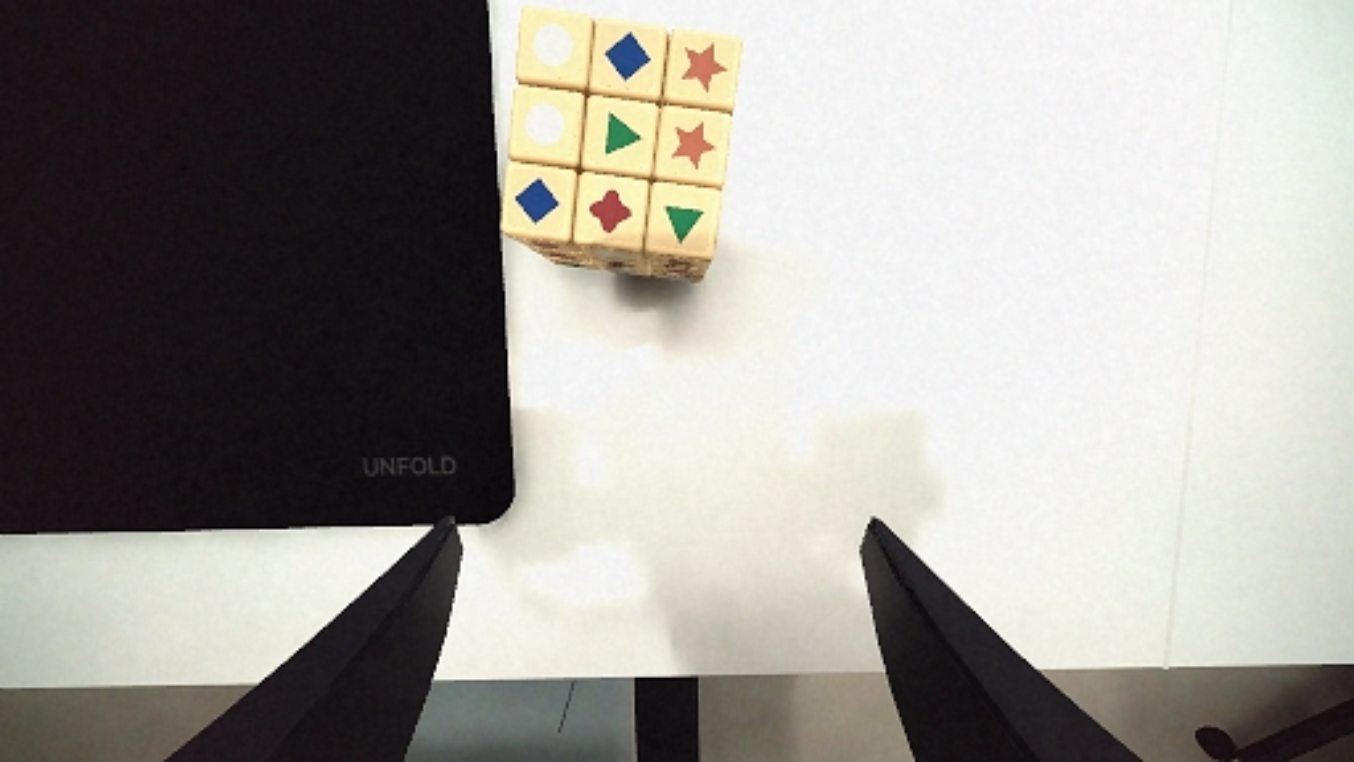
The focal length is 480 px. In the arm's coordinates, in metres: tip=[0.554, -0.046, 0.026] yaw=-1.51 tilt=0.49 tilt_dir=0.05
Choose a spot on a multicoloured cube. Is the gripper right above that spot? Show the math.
Multicoloured cube: pixel (638, 101)
Where the gripper would land: (669, 445)
Error right in the image ≈ -0.007 m
Error up in the image ≈ 0.105 m
Image right, in the arm's axes = (cos(yaw), sin(yaw)) = (cos(-1.51), sin(-1.51)) = (0.061, -0.998)
Image up, in the arm's axes = (-sin(yaw), cos(yaw)) = (0.998, 0.061)
Move = error right × image right + error up × image up = -0.007 × (0.061, -0.998) + 0.105 × (0.998, 0.061) = (0.104, 0.013) m
New position = tip + move = (0.554, -0.046) + (0.104, 0.013) = (0.658, -0.033) m
Distance to move = √(0.104² + 0.013²) = 0.105 m
Lined up (within 0.02 m)? 0.105 ≥ 0.02, so no
